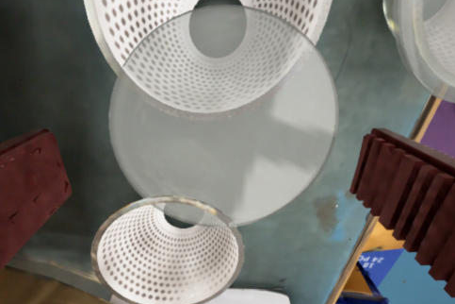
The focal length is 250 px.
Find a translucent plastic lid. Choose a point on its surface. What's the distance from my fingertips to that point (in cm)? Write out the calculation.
Where the fingertips would meet: pixel (213, 162), depth ≈ 7.9 cm
Translucent plastic lid: pixel (177, 130), depth ≈ 9.2 cm
Ahead = object depth - fingertip depth = 9.2 - 7.9 = 1.3 cm
Right of the fingertips ≈ -1.4 cm
Down from the fingertips ≈ -1.3 cm
Straight-line distance = sqrt(ahead^2 + right^2 + down^2) = sqrt(1.3^2 + (-1.4)^2 + (-1.3)^2) = 2.3 cm
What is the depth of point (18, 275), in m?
0.16
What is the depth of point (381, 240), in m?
0.78
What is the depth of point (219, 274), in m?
0.14
